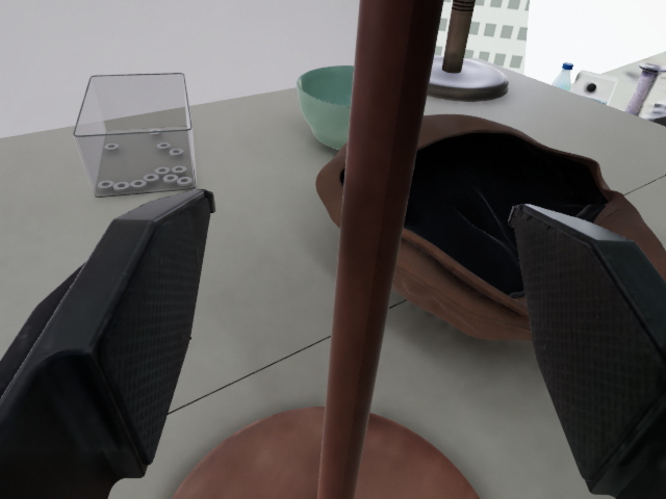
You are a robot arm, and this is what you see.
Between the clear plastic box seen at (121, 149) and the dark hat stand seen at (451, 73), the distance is 19.4 inches.
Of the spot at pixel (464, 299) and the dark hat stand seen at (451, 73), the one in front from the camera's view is the spot at pixel (464, 299).
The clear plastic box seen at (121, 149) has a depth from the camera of 15.6 inches.
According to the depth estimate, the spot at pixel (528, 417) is 10.6 inches from the camera.
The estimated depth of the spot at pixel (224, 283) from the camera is 13.5 inches.
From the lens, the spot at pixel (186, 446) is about 9.6 inches away.
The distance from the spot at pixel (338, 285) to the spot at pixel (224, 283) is 10.0 inches.
